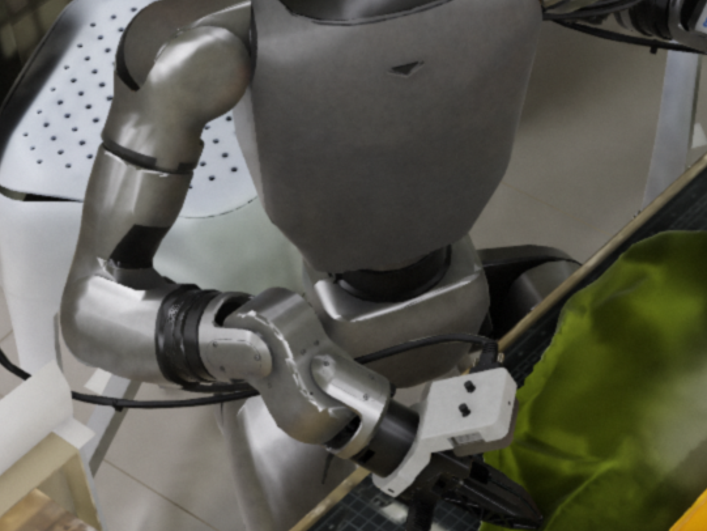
**Question:** What is the distance between the camera and the surface at (197, 253)?
a) 685 cm b) 231 cm c) 398 cm d) 134 cm
**Answer:** b) 231 cm

**Question:** Give the depth of the surface at (681, 462) relative to the camera.
a) 94 cm b) 183 cm
**Answer:** b) 183 cm

**Question:** How far off is the surface at (642, 348) from whoever took this picture?
a) 47 cm b) 189 cm c) 24 cm d) 95 cm
**Answer:** b) 189 cm

**Question:** Say whether the surface at (523, 514) sits closer to the lens than the surface at (33, 355) does.
a) No b) Yes
**Answer:** b) Yes

